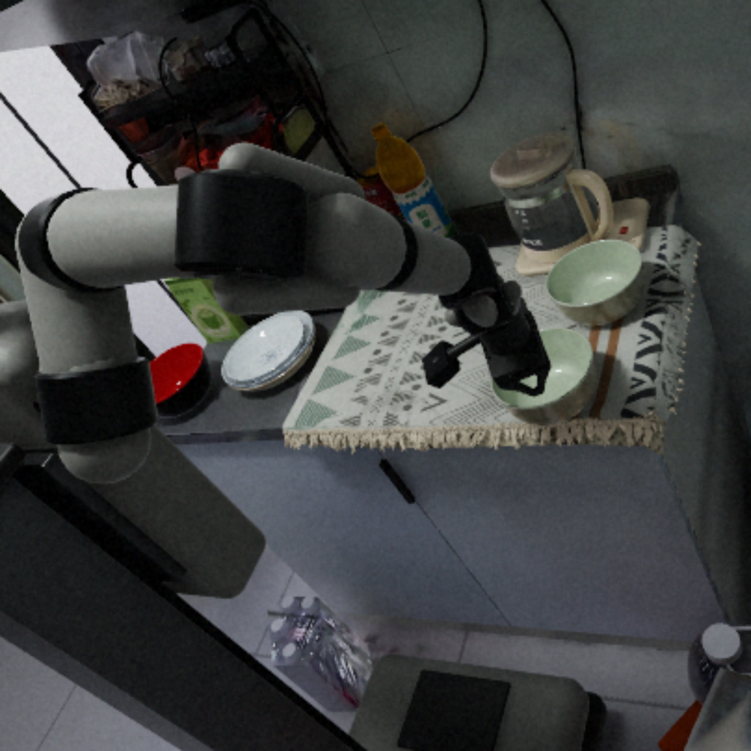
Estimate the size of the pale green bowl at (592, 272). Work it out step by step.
Physical size ≈ 14.8 cm
Opposite edges: (550, 299), (643, 268)
Size in pixels = √((643 − 550)² + (299 − 268)²) = 98 px
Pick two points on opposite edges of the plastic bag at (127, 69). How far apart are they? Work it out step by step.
Physical size ≈ 11.2 cm
Opposite edges: (117, 40), (138, 98)
Size in pixels = √((138 − 117)² + (98 − 40)²) = 62 px
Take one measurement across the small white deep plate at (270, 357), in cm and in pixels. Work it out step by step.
Physical size ≈ 16.8 cm
Opposite edges: (229, 377), (302, 322)
Size in pixels = √((302 − 229)² + (377 − 322)²) = 91 px
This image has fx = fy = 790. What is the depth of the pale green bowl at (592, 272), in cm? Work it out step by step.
Depth = focal length × physical size ÷ size in pixels = 790 × 14.8 ÷ 98 = 119.3 cm
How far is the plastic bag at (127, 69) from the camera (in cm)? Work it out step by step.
Depth = focal length × physical size ÷ size in pixels = 790 × 11.2 ÷ 62 = 142.7 cm
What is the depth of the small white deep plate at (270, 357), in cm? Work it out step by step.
Depth = focal length × physical size ÷ size in pixels = 790 × 16.8 ÷ 91 = 145.8 cm
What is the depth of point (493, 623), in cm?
172.9
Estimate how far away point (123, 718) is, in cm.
209.4
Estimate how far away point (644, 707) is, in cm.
156.1
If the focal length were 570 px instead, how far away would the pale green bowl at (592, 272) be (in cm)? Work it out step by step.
Depth = focal length × physical size ÷ size in pixels = 570 × 14.8 ÷ 98 = 86.1 cm
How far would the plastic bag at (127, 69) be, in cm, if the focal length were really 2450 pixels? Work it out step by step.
Depth = focal length × physical size ÷ size in pixels = 2450 × 11.2 ÷ 62 = 442.6 cm
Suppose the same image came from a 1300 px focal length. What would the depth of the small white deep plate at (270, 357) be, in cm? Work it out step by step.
Depth = focal length × physical size ÷ size in pixels = 1300 × 16.8 ÷ 91 = 240.0 cm
